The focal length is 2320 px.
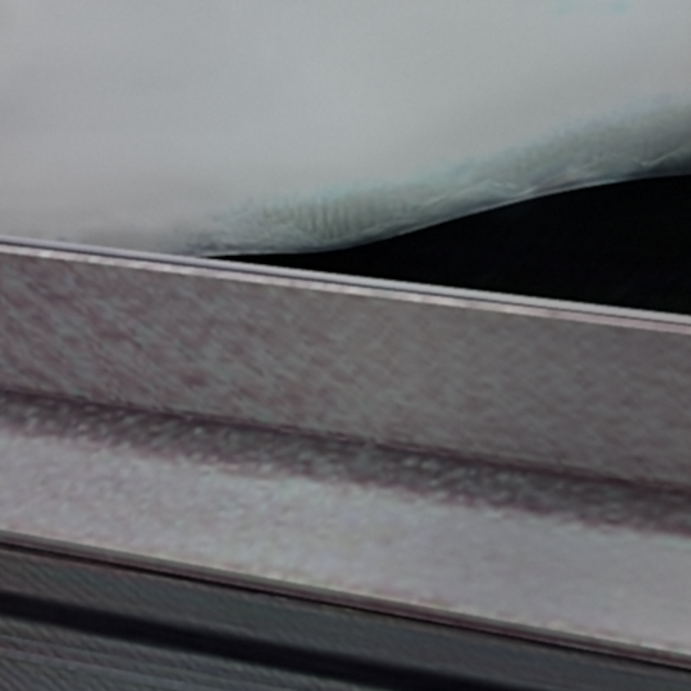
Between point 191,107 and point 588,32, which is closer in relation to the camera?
point 588,32

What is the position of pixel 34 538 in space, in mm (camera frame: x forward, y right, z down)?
(433, -57, 36)

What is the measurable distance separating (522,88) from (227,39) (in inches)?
3.39

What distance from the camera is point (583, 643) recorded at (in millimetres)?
388

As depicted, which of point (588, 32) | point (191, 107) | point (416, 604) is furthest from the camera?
point (191, 107)

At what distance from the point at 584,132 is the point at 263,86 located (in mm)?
84

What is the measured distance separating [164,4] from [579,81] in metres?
0.123

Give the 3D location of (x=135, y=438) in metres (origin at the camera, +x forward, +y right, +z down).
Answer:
(0.444, -0.040, 0.018)

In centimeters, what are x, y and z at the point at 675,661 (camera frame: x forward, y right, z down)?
(38.2, 5.4, 5.2)

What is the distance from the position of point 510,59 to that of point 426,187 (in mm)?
31

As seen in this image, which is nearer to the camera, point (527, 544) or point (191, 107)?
point (527, 544)

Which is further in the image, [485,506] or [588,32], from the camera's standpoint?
[588,32]

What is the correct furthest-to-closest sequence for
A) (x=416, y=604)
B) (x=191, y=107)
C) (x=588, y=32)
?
1. (x=191, y=107)
2. (x=588, y=32)
3. (x=416, y=604)

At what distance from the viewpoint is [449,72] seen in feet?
1.542

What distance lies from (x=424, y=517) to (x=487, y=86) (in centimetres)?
9.7

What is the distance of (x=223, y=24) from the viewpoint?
52.0 centimetres

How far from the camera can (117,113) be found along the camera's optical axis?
50.7 centimetres

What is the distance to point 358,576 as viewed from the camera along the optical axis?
40.7cm

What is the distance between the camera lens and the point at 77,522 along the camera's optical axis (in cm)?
43.2

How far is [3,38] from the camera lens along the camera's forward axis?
533 mm

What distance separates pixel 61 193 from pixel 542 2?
112mm

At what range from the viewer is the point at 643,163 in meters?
0.439

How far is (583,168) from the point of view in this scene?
0.445 metres
